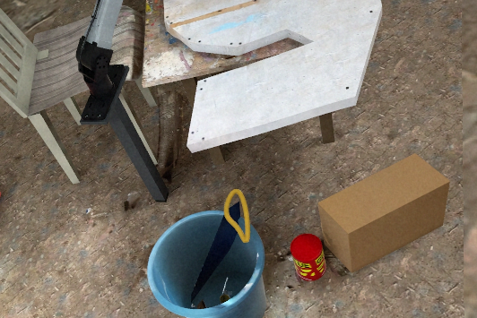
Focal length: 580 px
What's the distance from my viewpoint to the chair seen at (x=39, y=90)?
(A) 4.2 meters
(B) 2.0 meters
B
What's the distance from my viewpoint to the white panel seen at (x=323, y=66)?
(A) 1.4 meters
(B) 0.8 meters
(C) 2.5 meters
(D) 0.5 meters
A
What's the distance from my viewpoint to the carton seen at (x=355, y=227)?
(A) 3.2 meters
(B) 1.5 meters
B
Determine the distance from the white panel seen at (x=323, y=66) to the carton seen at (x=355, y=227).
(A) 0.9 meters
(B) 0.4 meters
B
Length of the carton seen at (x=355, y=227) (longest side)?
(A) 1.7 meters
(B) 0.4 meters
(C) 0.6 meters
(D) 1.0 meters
B
